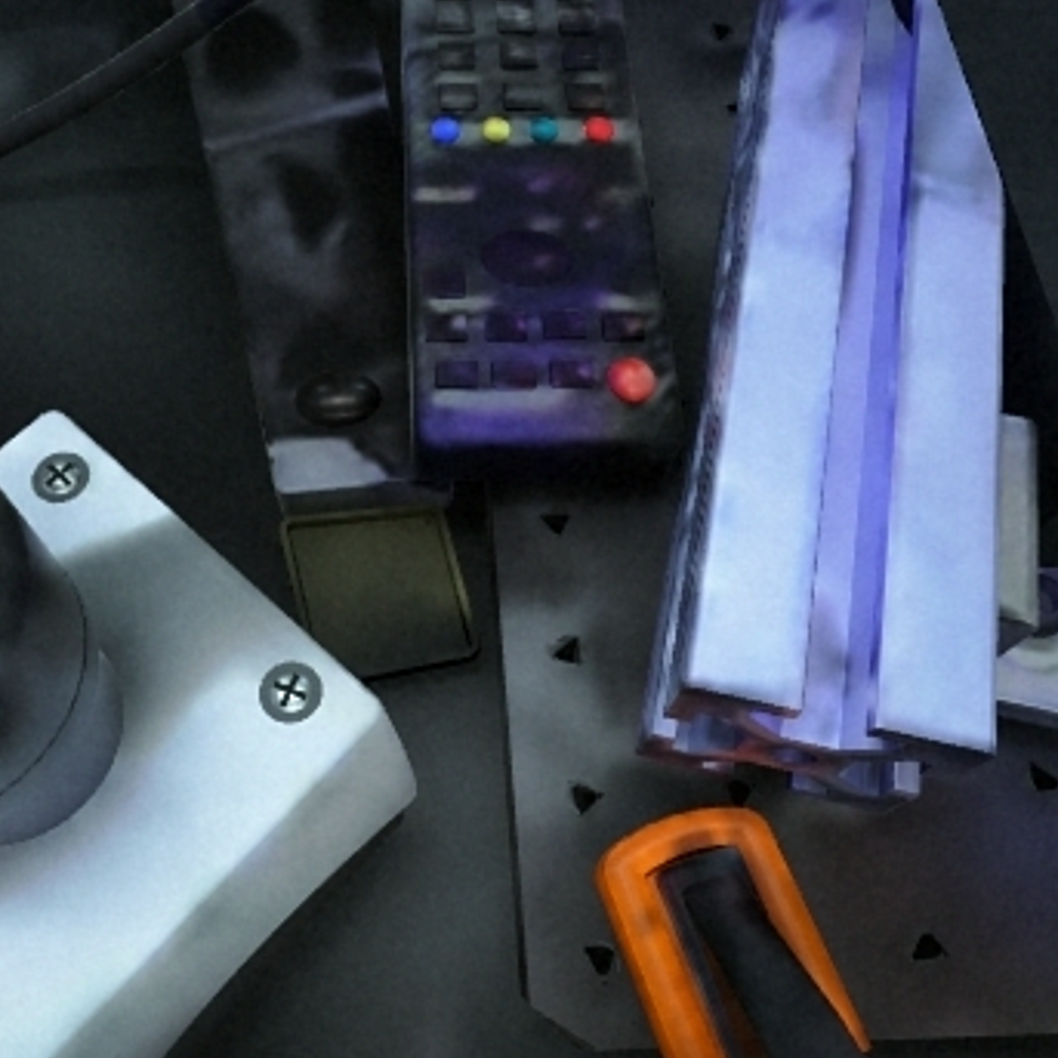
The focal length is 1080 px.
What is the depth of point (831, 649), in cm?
15.7
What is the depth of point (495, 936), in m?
0.182
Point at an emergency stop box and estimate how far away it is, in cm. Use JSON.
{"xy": [13, 729], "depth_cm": 10.5}
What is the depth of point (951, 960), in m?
0.167
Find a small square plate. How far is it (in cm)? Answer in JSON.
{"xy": [365, 618], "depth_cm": 20.4}
